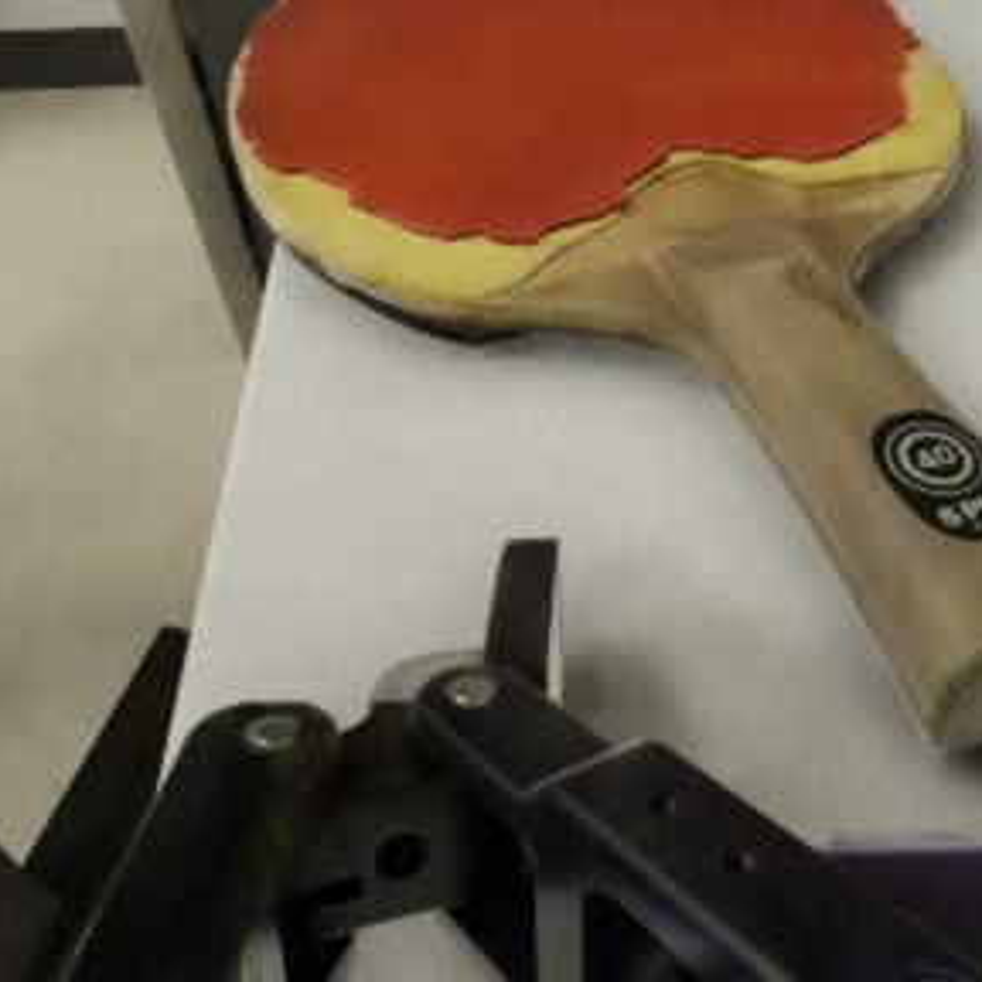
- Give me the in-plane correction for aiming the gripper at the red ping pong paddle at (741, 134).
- Just 0.5 centimetres left and 5.5 centimetres up.
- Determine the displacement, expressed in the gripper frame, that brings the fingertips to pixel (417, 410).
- Head 6.4 centimetres left, 1.3 centimetres up and 3.7 centimetres forward.
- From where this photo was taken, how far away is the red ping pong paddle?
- Somewhere near 23.2 centimetres.
